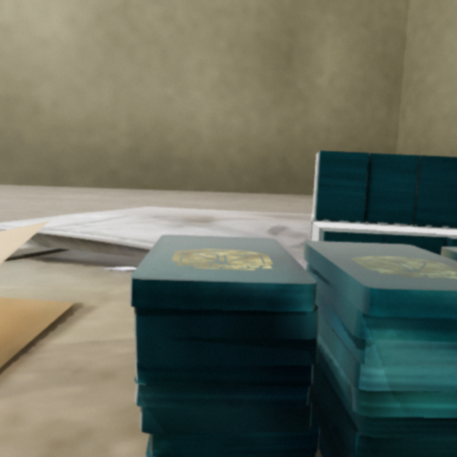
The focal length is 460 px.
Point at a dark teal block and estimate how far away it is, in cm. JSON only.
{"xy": [394, 186], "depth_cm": 43.6}
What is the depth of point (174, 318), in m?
0.12
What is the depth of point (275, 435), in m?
0.14
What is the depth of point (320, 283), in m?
0.18
